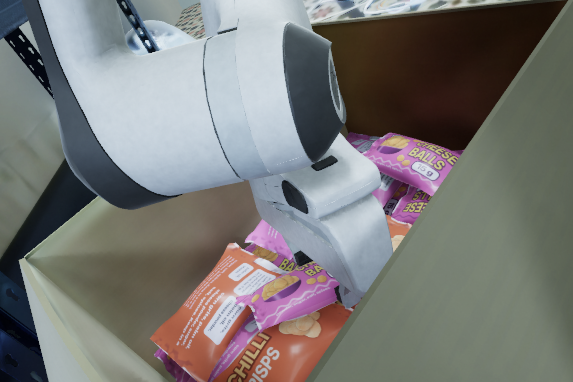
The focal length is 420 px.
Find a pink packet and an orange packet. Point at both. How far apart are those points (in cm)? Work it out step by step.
Pink packet: pixel (309, 285), depth ≈ 40.8 cm
Orange packet: pixel (193, 350), depth ≈ 42.9 cm
Difference across the image ≈ 13.7 cm
Depth difference = 42.9 − 40.8 = 2.1 cm
Distance = √(difference across the image² + depth difference²) = √(13.7² + 2.1²) = 13.9 cm
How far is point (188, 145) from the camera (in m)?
0.240
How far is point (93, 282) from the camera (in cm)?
43.1
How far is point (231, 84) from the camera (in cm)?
22.9
